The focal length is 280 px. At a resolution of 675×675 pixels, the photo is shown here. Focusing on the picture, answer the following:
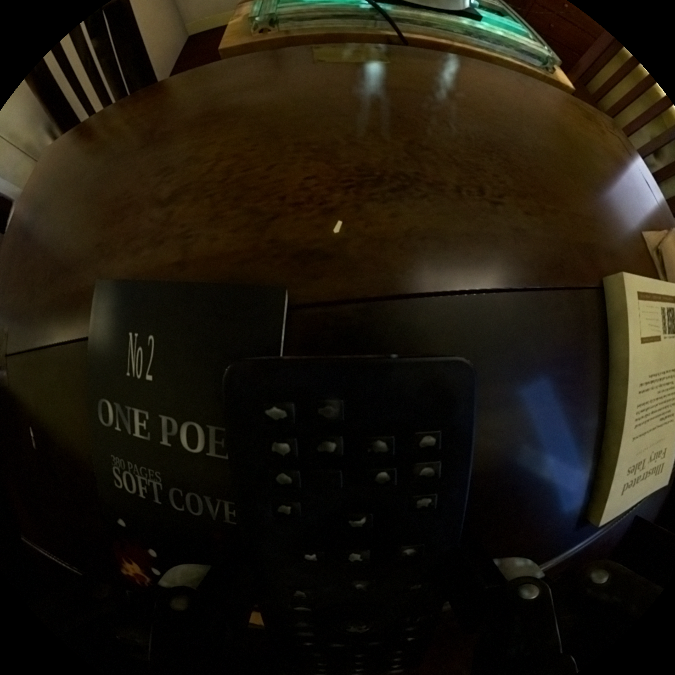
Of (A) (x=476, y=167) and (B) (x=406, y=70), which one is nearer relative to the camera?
(A) (x=476, y=167)

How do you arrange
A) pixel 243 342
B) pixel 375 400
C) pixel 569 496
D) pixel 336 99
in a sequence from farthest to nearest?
pixel 336 99 > pixel 569 496 > pixel 243 342 > pixel 375 400

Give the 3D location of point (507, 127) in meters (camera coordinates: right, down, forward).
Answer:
(0.156, -0.194, 0.174)

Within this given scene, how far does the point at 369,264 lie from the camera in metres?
0.145

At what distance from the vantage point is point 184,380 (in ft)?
0.350

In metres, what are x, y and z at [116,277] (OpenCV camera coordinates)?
(-0.147, -0.040, 0.144)

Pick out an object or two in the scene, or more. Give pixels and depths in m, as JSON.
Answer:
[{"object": "remote control", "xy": [324, 477], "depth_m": 0.057}]

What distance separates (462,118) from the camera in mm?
173

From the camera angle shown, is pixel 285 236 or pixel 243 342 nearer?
pixel 243 342

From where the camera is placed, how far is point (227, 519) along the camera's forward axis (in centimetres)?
10.5

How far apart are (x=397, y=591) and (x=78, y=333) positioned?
0.740 feet

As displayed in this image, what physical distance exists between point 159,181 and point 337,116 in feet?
0.466

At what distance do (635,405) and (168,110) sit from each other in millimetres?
478

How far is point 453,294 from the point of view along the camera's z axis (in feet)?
0.469

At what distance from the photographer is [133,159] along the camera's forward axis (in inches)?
6.51

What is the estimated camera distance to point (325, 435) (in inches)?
2.26

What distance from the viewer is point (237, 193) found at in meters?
0.154

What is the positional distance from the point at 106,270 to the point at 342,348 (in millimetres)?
170
